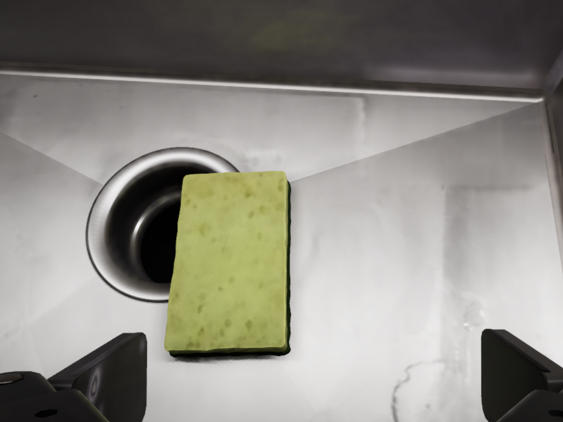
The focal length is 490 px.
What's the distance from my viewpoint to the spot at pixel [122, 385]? Around 11.4 centimeters.
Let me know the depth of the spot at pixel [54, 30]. Maybe 35.5 centimeters.
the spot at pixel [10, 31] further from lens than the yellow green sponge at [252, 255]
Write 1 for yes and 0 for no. 1
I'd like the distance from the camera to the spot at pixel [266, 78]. 37.2 centimeters.
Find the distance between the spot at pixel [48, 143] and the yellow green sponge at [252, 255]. My estimate is 18.3 centimeters.
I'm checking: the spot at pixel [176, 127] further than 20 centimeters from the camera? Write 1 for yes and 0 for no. 1
